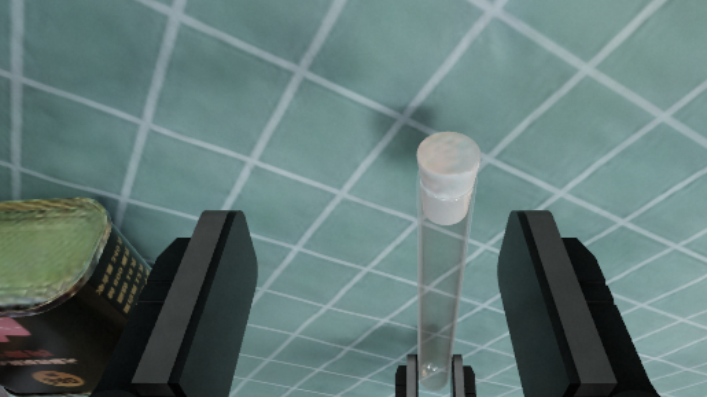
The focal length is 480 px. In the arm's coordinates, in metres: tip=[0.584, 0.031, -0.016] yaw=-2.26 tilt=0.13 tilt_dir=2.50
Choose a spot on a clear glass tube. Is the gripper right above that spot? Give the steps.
Clear glass tube: pixel (434, 246)
Spot straight below the gripper: (377, 42)
Offset right in the picture ≈ 0.020 m
Offset up in the picture ≈ -0.062 m
Picture right, in the arm's axes = (cos(yaw), sin(yaw)) = (cos(-2.26), sin(-2.26)) = (-0.636, -0.772)
Picture up, in the arm's axes = (-sin(yaw), cos(yaw)) = (0.772, -0.636)
Move = offset right × picture right + offset up × picture up = 0.020 × (-0.636, -0.772) + (-0.062) × (0.772, -0.636) = (-0.061, 0.024) m
New position = tip + move = (0.584, 0.031) + (-0.061, 0.024) = (0.523, 0.055) m
Distance to move = √((-0.061)² + 0.024²) = 0.066 m
Lined up (within 0.02 m)? 0.066 ≥ 0.02, so no
